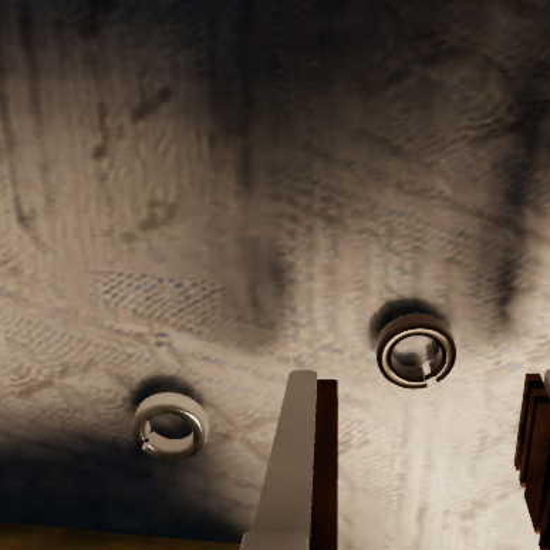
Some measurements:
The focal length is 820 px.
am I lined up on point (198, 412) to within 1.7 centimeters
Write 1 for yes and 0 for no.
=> 0
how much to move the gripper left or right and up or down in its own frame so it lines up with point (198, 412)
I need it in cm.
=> left by 3.8 centimeters, down by 1.0 centimeters
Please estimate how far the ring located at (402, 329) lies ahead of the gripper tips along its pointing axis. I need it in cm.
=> around 1.4 centimeters
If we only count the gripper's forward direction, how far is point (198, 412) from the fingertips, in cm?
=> around 1.7 centimeters
